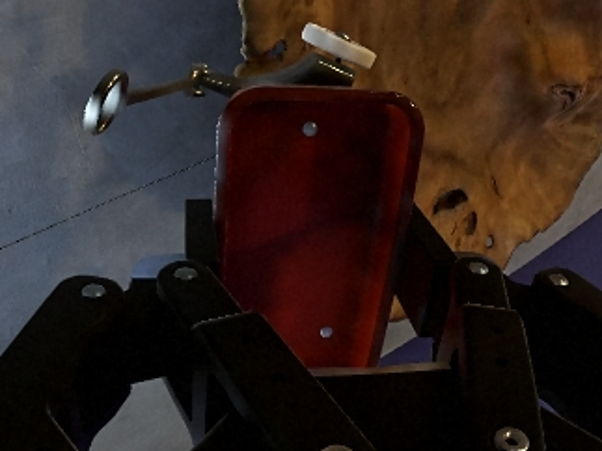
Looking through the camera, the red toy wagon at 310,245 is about 6.7 inches away.
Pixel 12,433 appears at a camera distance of 3.0 inches.
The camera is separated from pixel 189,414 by 4.5 inches.
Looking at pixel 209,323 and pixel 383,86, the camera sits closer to pixel 209,323.
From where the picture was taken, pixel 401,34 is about 10.8 inches away.
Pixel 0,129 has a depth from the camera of 7.9 inches.
